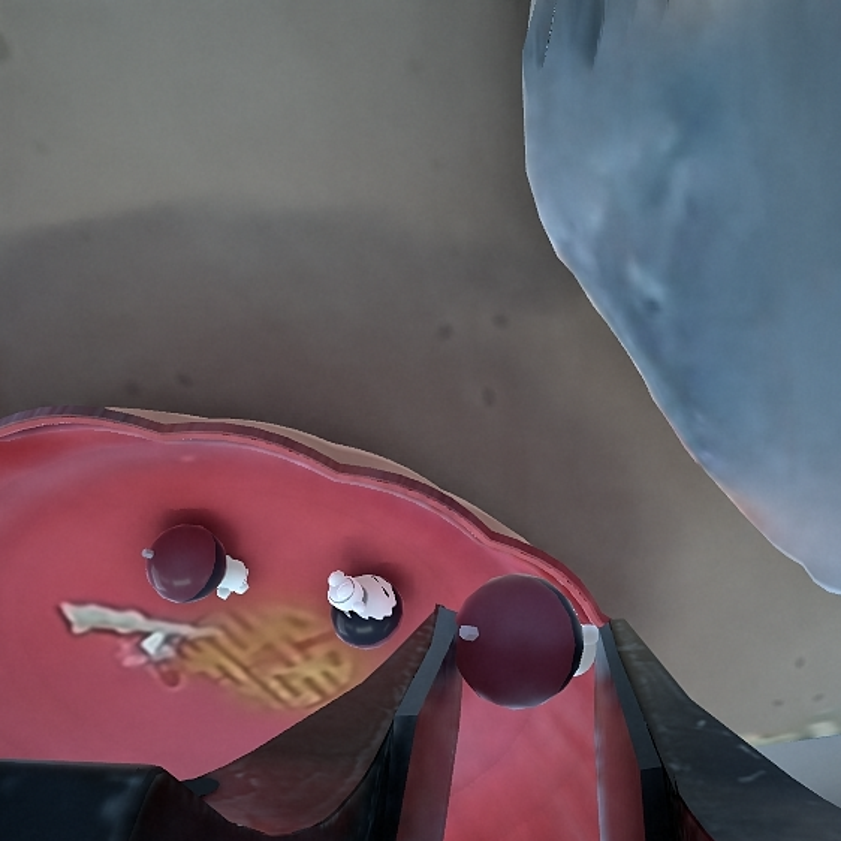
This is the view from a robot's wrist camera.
> Find the depth of the ornament at (517, 656).
About 12.8 cm.
> How much is the width of the ornament at (517, 656)?
About 2.0 cm.
